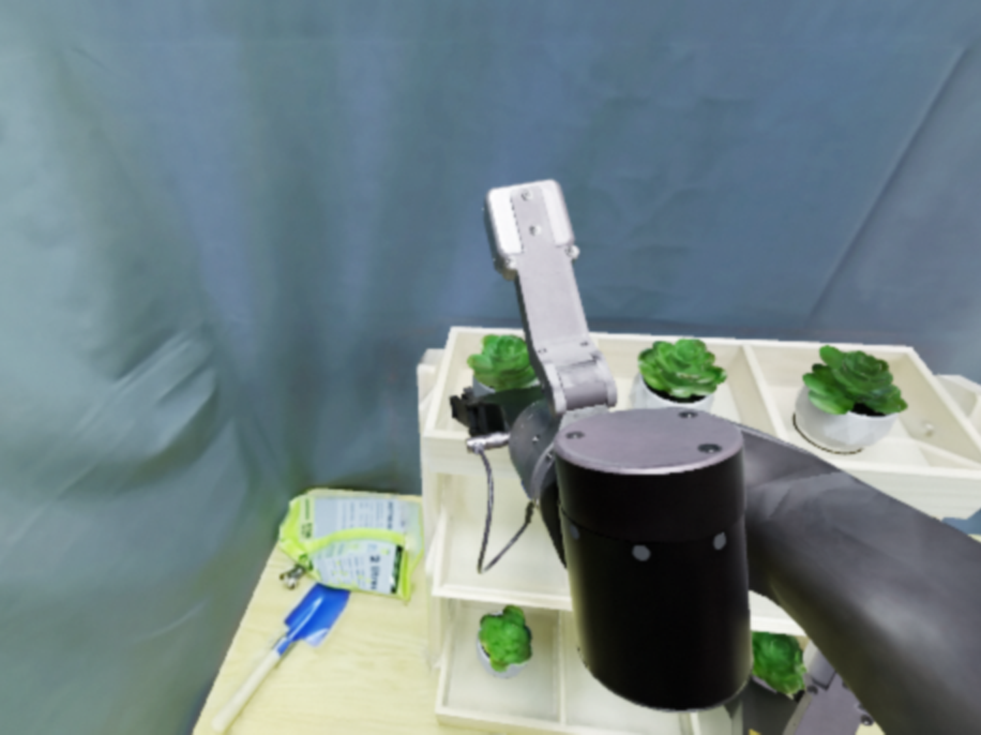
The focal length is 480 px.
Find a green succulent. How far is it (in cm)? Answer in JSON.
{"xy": [503, 634], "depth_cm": 51.5}
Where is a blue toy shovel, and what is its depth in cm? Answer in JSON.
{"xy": [312, 621], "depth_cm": 61.3}
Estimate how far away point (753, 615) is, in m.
0.44
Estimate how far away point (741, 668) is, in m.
0.14
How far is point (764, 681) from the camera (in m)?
0.46
